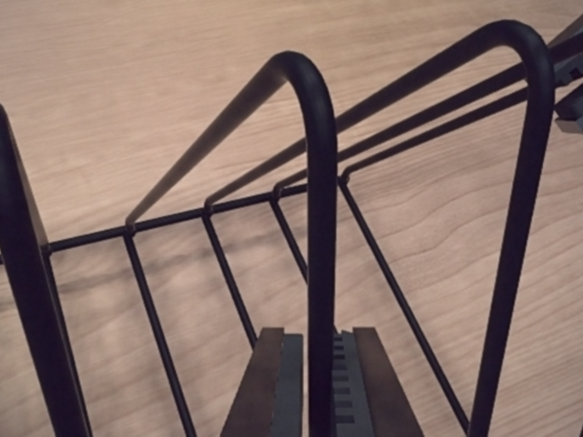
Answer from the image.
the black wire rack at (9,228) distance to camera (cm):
6
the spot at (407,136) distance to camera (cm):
34
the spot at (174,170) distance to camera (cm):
14
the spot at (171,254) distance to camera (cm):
28
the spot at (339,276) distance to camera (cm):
29
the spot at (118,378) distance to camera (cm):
25
